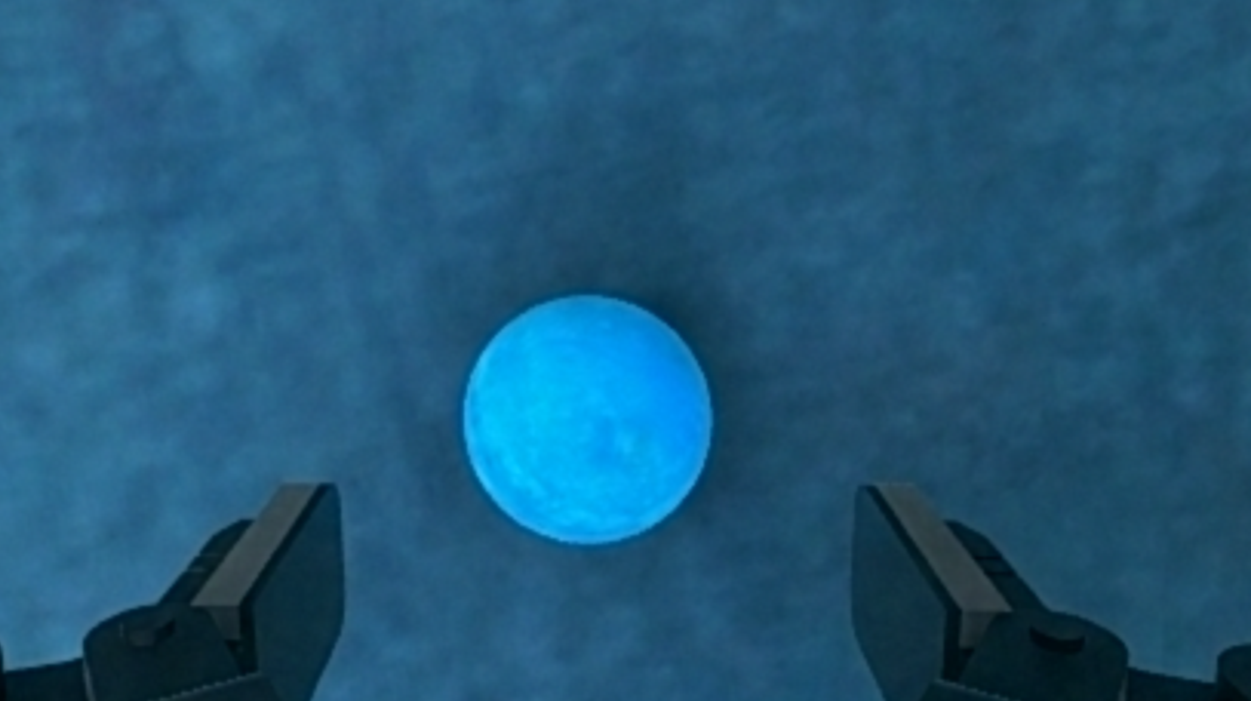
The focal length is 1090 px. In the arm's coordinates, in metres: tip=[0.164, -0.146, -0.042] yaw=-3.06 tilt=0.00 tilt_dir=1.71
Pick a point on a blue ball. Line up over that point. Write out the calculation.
Blue ball: at (551, 392)
Where the gripper would land: (594, 427)
Gap right in the picture ≈ -0.008 m
Gap up in the picture ≈ 0.006 m
Picture right, in the arm's axes = (cos(yaw), sin(yaw)) = (cos(-3.06), sin(-3.06)) = (-0.997, -0.082)
Picture up, in the arm's axes = (-sin(yaw), cos(yaw)) = (0.082, -0.997)
Move = gap right × picture right + gap up × picture up = -0.008 × (-0.997, -0.082) + 0.006 × (0.082, -0.997) = (0.008, -0.005) m
Goal = tip + move = (0.164, -0.146) + (0.008, -0.005) = (0.172, -0.151) m
Length of the move = √(0.008² + (-0.005)²) = 0.009 m
Already lined up (within 0.02 m)? 0.009 < 0.02, so yes
